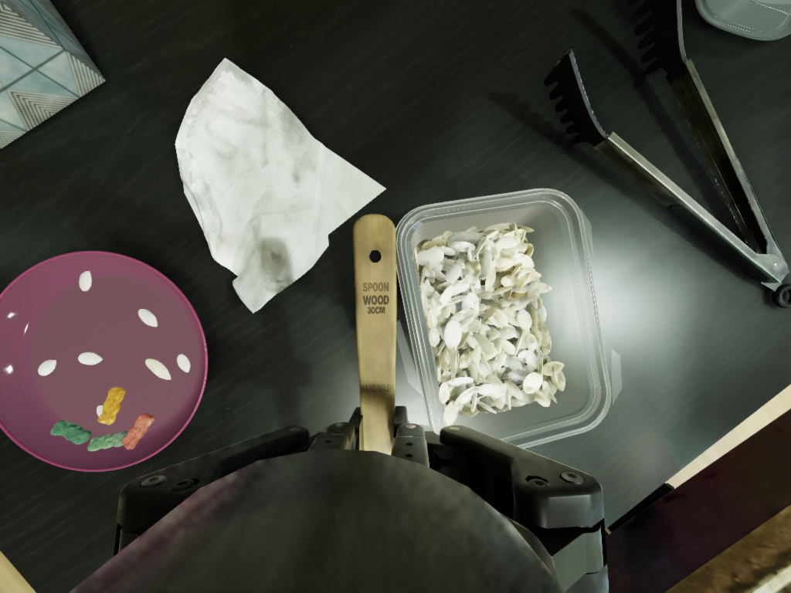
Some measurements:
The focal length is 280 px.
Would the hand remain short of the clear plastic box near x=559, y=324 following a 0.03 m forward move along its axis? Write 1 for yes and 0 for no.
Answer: 1
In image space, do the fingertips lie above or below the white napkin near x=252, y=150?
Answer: In the frame, the fingertips are below the white napkin near x=252, y=150.
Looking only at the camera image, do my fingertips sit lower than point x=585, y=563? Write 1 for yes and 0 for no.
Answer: 0.
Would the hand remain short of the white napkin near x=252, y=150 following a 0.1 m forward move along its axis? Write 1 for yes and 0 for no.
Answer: 0
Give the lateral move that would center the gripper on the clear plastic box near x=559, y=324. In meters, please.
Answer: For the clear plastic box near x=559, y=324: 0.141 m right.
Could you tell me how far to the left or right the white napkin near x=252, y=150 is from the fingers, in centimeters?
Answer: Maybe 11.6 cm left.
